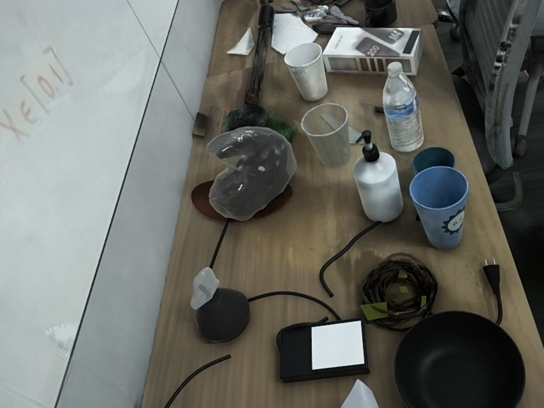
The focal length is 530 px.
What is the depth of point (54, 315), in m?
0.718
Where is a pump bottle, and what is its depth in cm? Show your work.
Location: (374, 171)
Endpoints: (355, 180), (397, 171)
Apparent size = sqrt((397 - 355)^2 + (180 - 171)^2) = 43 px
Actual size ≈ 7.3 cm
Distance = focal length * actual size / apparent size = 530 * 7.3 / 43 = 90.0 cm
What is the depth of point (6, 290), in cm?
64.4
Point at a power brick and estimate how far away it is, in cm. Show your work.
Location: (350, 356)
Endpoints: (280, 355), (367, 345)
Apparent size = sqrt((367 - 280)^2 + (355 - 345)^2) = 88 px
Actual size ≈ 13.9 cm
Distance = focal length * actual size / apparent size = 530 * 13.9 / 88 = 83.7 cm
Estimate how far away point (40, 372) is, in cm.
67.4
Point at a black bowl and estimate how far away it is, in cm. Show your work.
Location: (462, 375)
Endpoints: (397, 388), (519, 351)
Apparent size = sqrt((519 - 397)^2 + (388 - 351)^2) = 127 px
Actual size ≈ 17.1 cm
Distance = focal length * actual size / apparent size = 530 * 17.1 / 127 = 71.4 cm
